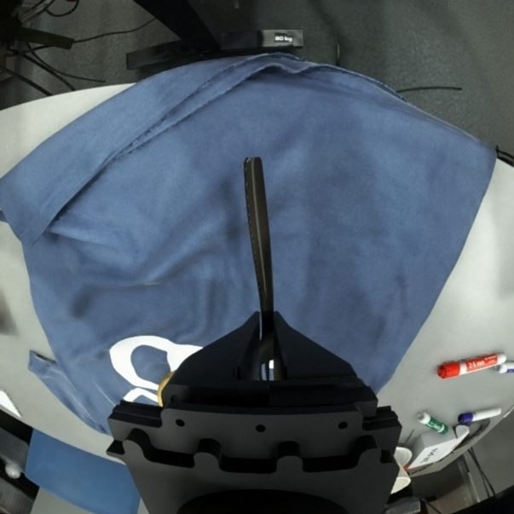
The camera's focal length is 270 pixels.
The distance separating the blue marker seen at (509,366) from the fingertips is 40.3 centimetres.
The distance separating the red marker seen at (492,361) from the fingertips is 33.8 centimetres.
